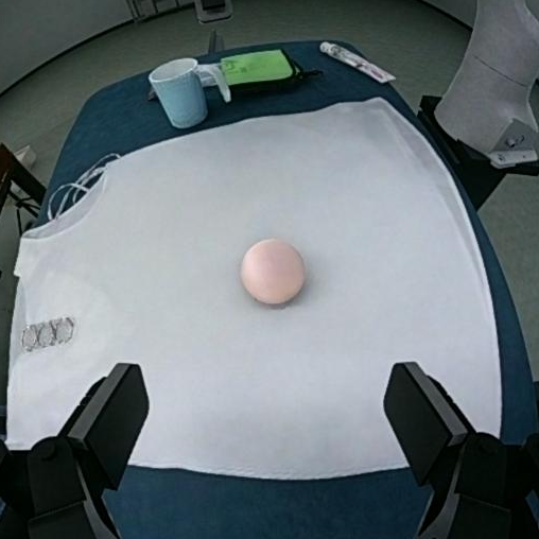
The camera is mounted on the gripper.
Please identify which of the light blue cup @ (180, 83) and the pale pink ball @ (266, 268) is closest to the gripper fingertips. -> the pale pink ball
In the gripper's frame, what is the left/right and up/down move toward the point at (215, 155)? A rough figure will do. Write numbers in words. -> left seven centimetres, then up twelve centimetres
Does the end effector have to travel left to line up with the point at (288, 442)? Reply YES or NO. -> NO
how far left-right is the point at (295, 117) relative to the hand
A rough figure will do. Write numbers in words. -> right five centimetres
